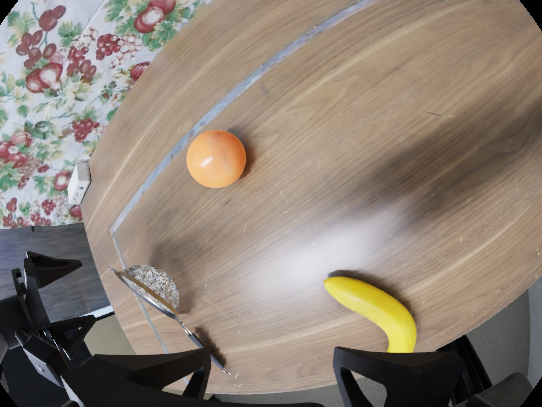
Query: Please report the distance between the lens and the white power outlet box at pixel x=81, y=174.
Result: ~494 mm
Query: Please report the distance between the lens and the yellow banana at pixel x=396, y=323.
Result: ~192 mm
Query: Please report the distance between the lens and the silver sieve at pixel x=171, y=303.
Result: ~307 mm
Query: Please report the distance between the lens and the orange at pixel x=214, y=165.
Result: ~241 mm
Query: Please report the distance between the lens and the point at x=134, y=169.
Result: ~412 mm
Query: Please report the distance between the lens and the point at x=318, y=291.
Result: ~266 mm
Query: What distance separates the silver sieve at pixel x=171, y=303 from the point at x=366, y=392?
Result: ~1538 mm
